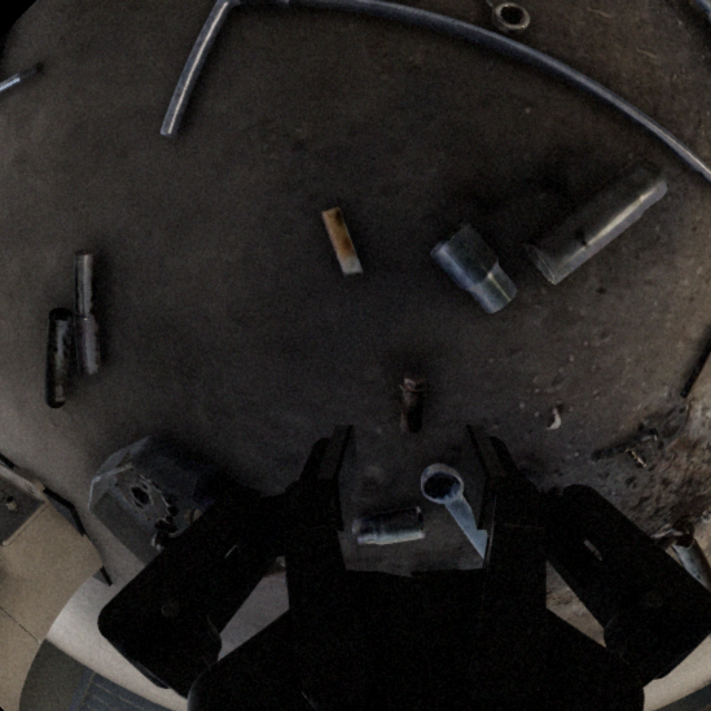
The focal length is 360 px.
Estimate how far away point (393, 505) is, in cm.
21.6
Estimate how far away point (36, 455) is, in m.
0.220
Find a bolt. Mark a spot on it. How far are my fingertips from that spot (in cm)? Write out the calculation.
Where the fingertips would meet: at (409, 452), depth ≈ 13.5 cm
Bolt: at (409, 421), depth ≈ 17.5 cm
Ahead = object depth - fingertip depth = 17.5 - 13.5 = 4.0 cm
Right of the fingertips ≈ 0.1 cm
Down from the fingertips ≈ -0.7 cm
Straight-line distance = sqrt(ahead^2 + right^2 + down^2) = sqrt(4.0^2 + 0.1^2 + (-0.7)^2) = 4.1 cm
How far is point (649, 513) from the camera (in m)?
0.228
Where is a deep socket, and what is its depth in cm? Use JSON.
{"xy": [570, 241], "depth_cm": 12.5}
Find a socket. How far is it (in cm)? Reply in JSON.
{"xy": [368, 530], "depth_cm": 20.4}
